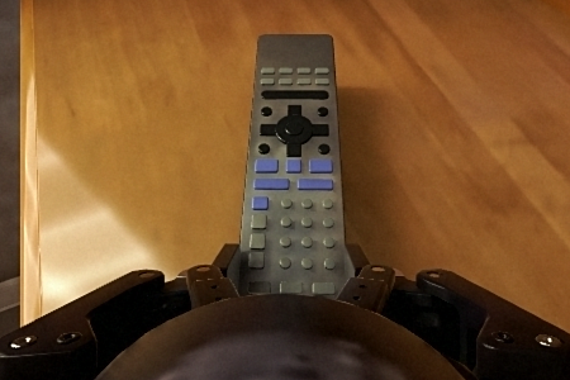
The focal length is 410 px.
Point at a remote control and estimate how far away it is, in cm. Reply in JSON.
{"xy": [307, 213], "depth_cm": 20.5}
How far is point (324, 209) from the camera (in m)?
0.206
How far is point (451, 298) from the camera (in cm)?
12.7
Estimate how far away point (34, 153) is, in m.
0.291
